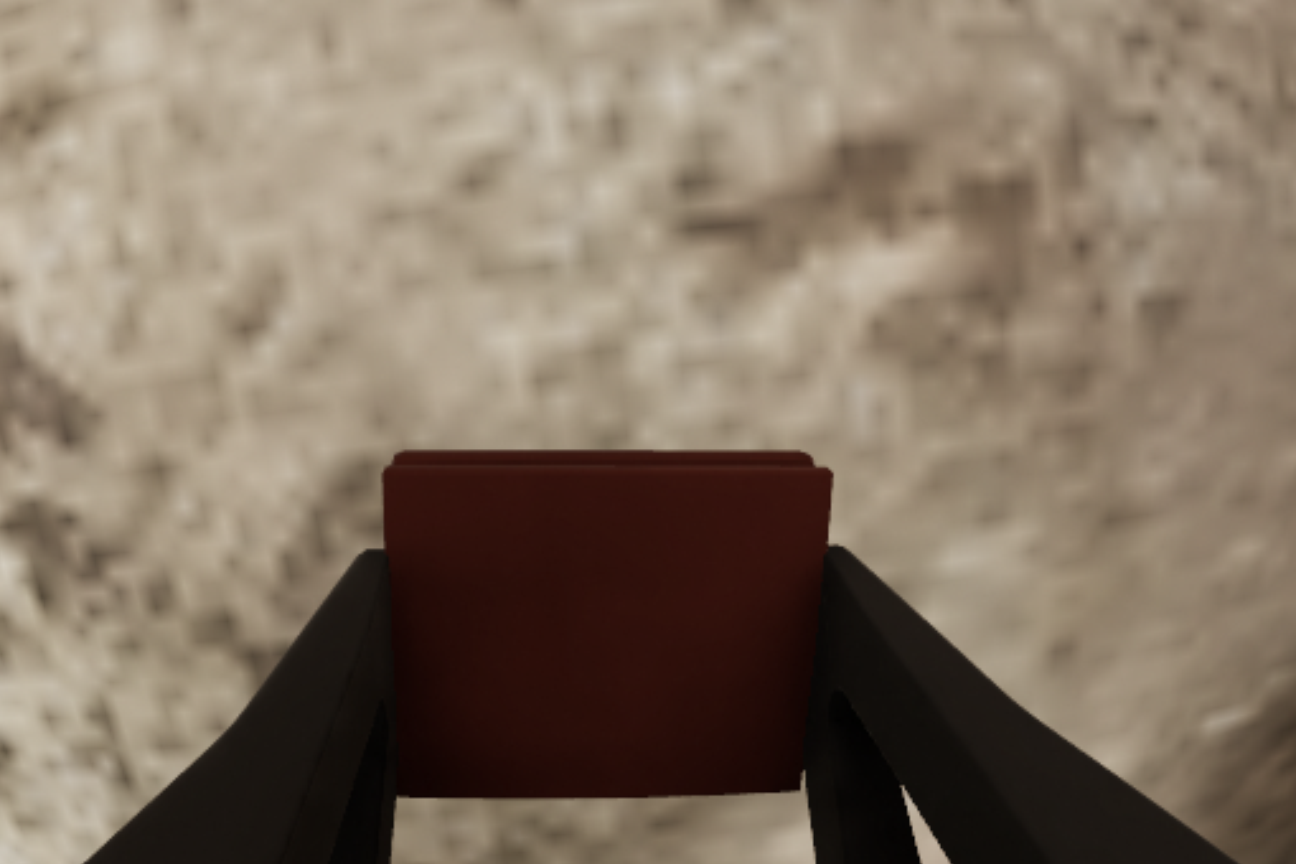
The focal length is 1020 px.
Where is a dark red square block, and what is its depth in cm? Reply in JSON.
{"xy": [707, 595], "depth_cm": 9.9}
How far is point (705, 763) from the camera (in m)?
0.103
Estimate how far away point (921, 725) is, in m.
0.073
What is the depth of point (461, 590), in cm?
9.9
